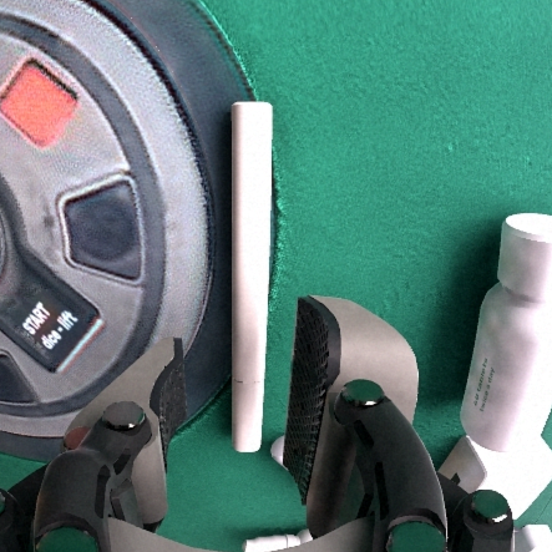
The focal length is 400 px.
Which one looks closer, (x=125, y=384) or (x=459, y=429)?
(x=125, y=384)

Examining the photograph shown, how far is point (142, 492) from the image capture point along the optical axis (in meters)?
0.071

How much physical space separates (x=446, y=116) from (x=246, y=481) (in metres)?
0.177

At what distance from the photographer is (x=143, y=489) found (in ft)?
0.232

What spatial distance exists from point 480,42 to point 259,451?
0.185 meters

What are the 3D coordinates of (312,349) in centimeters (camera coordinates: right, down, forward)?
(0.9, 1.7, 9.4)

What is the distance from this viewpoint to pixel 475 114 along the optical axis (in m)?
0.119

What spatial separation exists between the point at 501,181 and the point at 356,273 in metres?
0.065

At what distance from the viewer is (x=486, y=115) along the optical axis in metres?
0.120

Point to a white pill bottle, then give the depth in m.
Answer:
(506,339), 0.121 m

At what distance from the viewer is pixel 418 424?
6.73 inches

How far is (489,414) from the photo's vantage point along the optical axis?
13.3 cm

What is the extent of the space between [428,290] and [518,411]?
0.194 ft

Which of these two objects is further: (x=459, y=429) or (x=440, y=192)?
(x=459, y=429)

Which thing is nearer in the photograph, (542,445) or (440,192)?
(440,192)

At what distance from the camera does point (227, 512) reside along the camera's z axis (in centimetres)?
18.6

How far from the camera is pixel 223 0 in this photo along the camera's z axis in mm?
99

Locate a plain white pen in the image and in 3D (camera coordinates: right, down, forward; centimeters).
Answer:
(253, 360), at (-0.7, 2.9, 13.3)

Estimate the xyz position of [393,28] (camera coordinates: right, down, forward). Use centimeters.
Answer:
(3.9, -7.7, 10.6)
